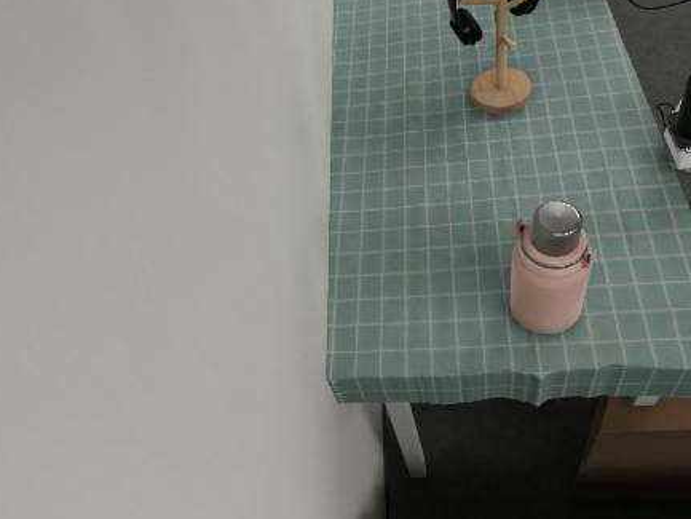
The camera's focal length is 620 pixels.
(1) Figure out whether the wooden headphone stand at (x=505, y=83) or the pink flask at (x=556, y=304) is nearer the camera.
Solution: pink flask
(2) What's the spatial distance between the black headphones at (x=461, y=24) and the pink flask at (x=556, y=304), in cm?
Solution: 54.7
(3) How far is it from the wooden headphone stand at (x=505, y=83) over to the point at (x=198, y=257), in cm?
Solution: 89.1
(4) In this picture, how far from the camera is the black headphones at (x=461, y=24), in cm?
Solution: 111.5
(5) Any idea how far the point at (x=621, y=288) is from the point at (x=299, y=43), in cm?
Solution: 64.7
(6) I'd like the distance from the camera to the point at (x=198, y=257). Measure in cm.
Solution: 51.9
